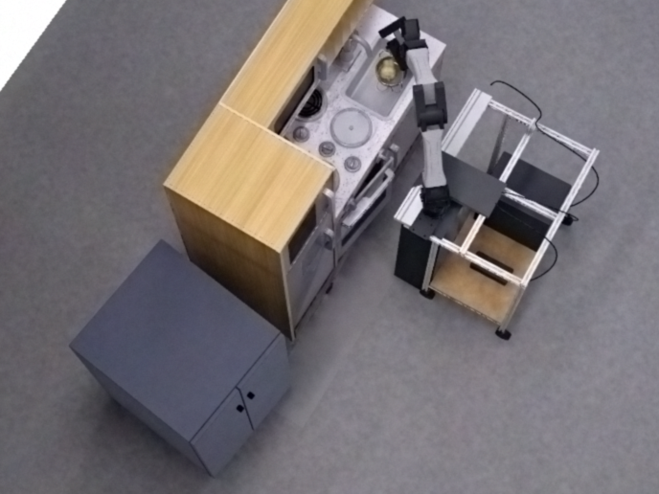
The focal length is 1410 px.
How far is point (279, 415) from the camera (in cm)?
485.2
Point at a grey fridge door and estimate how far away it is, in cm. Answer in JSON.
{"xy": [307, 264], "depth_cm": 444.2}
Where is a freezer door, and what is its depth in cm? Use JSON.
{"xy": [326, 193], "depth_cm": 399.2}
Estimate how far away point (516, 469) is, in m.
4.816
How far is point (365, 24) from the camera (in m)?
4.571
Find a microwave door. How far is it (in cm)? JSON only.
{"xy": [318, 70], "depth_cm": 418.6}
